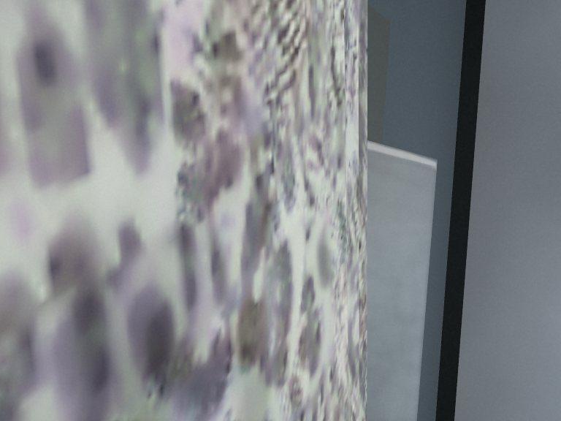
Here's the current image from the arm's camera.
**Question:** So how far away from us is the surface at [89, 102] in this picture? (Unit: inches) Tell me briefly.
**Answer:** From the lens, the surface at [89, 102] is about 3.7in away.

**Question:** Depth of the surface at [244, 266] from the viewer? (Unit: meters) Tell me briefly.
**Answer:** The camera is separated from the surface at [244, 266] by 0.139m.

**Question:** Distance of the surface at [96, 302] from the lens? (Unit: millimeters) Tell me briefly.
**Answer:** The camera is separated from the surface at [96, 302] by 98mm.

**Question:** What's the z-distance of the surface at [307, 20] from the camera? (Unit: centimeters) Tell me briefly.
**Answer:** From the lens, the surface at [307, 20] is about 15.9cm away.

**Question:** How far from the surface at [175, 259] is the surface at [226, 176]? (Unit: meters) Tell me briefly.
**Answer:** Going straight from the surface at [226, 176] to the surface at [175, 259] covers 0.019m.

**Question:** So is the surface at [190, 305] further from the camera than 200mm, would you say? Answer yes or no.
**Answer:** no

